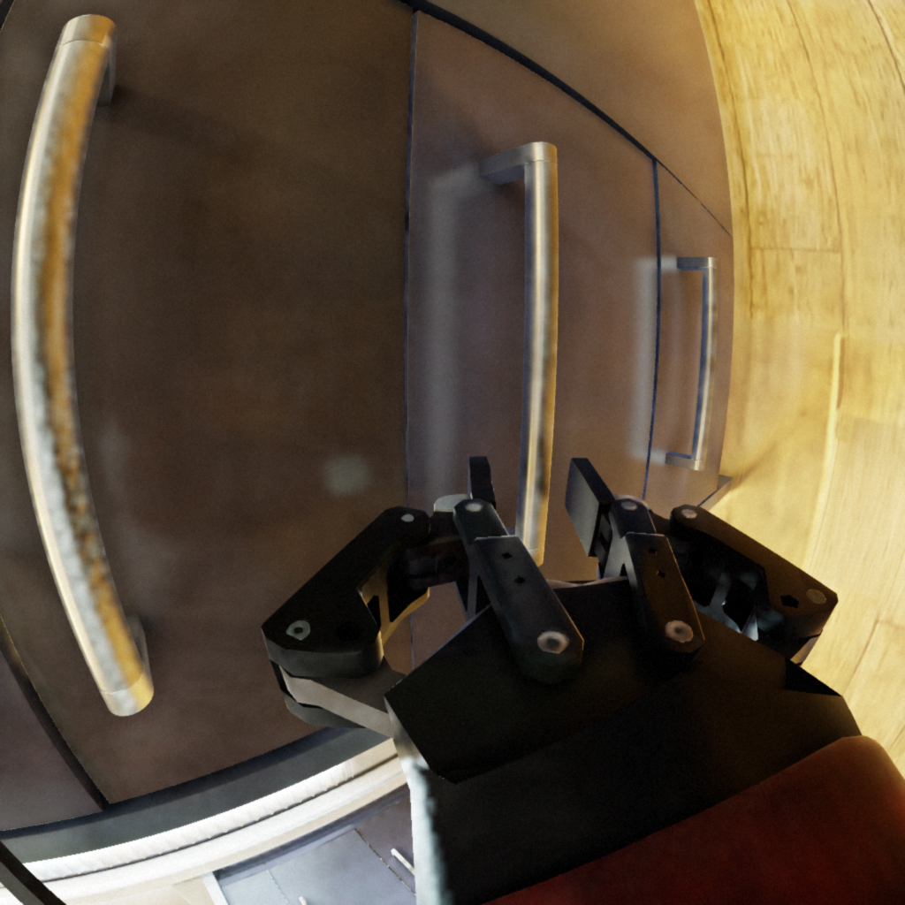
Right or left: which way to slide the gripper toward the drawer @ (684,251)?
right
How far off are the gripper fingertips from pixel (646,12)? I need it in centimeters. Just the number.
44.3
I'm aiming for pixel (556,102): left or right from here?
right
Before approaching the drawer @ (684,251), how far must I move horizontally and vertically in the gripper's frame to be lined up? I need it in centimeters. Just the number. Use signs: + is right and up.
[16.8, 11.2]
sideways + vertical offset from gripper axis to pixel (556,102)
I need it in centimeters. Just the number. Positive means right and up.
[2.9, 18.0]
